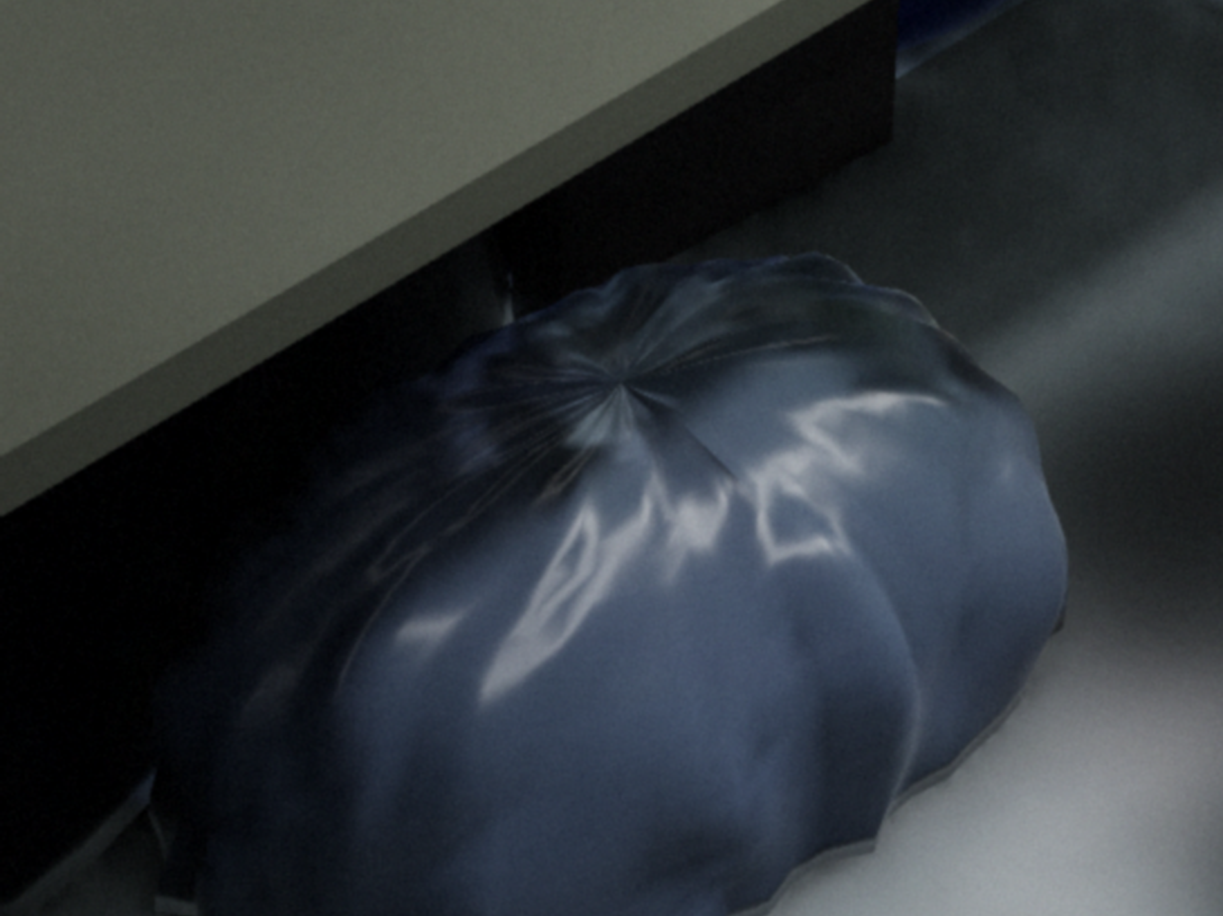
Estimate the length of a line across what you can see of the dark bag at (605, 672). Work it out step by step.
Real size ~ 23.9 cm
Opposite edges: (351, 408), (802, 877)
Size in pixels = sqrt((802 - 351)**2 + (877 - 408)**2) = 651 px
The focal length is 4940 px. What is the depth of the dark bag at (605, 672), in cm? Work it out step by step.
Depth = focal length * real size / size in pixels = 4940 * 23.9 / 651 = 181.4 cm
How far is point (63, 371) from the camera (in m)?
1.37
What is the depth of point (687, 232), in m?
2.16
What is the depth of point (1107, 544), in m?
2.00
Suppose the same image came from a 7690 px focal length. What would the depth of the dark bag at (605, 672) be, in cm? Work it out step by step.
Depth = focal length * real size / size in pixels = 7690 * 23.9 / 651 = 282.3 cm
